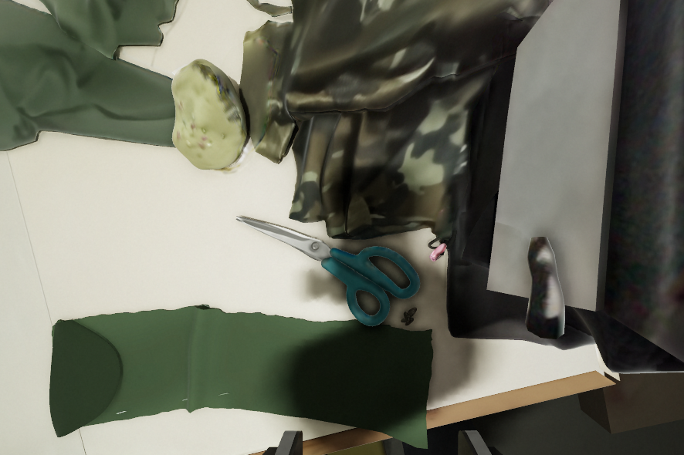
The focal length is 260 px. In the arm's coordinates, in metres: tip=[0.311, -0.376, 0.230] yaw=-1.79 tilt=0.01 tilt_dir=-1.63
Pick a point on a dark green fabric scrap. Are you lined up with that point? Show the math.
Dark green fabric scrap: at (103, 18)
Going straight down, the gripper lands at: (368, 318)
Error right in the picture ≈ -0.274 m
Error up in the picture ≈ 0.313 m
Picture right, in the arm's axes = (cos(yaw), sin(yaw)) = (cos(-1.79), sin(-1.79)) = (-0.217, -0.976)
Picture up, in the arm's axes = (-sin(yaw), cos(yaw)) = (0.976, -0.217)
Move = error right * picture right + error up * picture up = -0.274 * (-0.217, -0.976) + 0.313 * (0.976, -0.217) = (0.365, 0.200) m
Target = tip + move = (0.311, -0.376) + (0.365, 0.200) = (0.676, -0.176) m
Length of the move = sqrt(0.365^2 + 0.200^2) = 0.416 m
Lined up (within 0.02 m)? 0.416 >= 0.02, so no
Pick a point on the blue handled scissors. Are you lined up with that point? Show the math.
Blue handled scissors: at (336, 264)
Going straight down, the gripper lands at: (368, 318)
Error right in the picture ≈ -0.033 m
Error up in the picture ≈ 0.058 m
Picture right, in the arm's axes = (cos(yaw), sin(yaw)) = (cos(-1.79), sin(-1.79)) = (-0.217, -0.976)
Picture up, in the arm's axes = (-sin(yaw), cos(yaw)) = (0.976, -0.217)
Move = error right * picture right + error up * picture up = -0.033 * (-0.217, -0.976) + 0.058 * (0.976, -0.217) = (0.064, 0.020) m
Target = tip + move = (0.311, -0.376) + (0.064, 0.020) = (0.375, -0.356) m
Length of the move = sqrt(0.064^2 + 0.020^2) = 0.067 m
Lined up (within 0.02 m)? 0.067 >= 0.02, so no
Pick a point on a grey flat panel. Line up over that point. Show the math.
Grey flat panel: at (556, 142)
Going straight down, the gripper lands at: (368, 318)
Error right in the picture ≈ 0.106 m
Error up in the picture ≈ 0.144 m
Picture right, in the arm's axes = (cos(yaw), sin(yaw)) = (cos(-1.79), sin(-1.79)) = (-0.217, -0.976)
Picture up, in the arm's axes = (-sin(yaw), cos(yaw)) = (0.976, -0.217)
Move = error right * picture right + error up * picture up = 0.106 * (-0.217, -0.976) + 0.144 * (0.976, -0.217) = (0.118, -0.135) m
Target = tip + move = (0.311, -0.376) + (0.118, -0.135) = (0.429, -0.511) m
Length of the move = sqrt(0.118^2 + (-0.135)^2) = 0.179 m
Lined up before moving (within 0.02 m)? 0.179 >= 0.02, so no
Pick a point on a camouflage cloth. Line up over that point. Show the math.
Camouflage cloth: at (392, 72)
Going straight down, the gripper lands at: (368, 318)
Error right in the picture ≈ 0.022 m
Error up in the picture ≈ 0.238 m
Picture right, in the arm's axes = (cos(yaw), sin(yaw)) = (cos(-1.79), sin(-1.79)) = (-0.217, -0.976)
Picture up, in the arm's axes = (-sin(yaw), cos(yaw)) = (0.976, -0.217)
Move = error right * picture right + error up * picture up = 0.022 * (-0.217, -0.976) + 0.238 * (0.976, -0.217) = (0.228, -0.073) m
Target = tip + move = (0.311, -0.376) + (0.228, -0.073) = (0.539, -0.449) m
Length of the move = sqrt(0.228^2 + (-0.073)^2) = 0.239 m
Lined up before moving (within 0.02 m)? 0.239 >= 0.02, so no
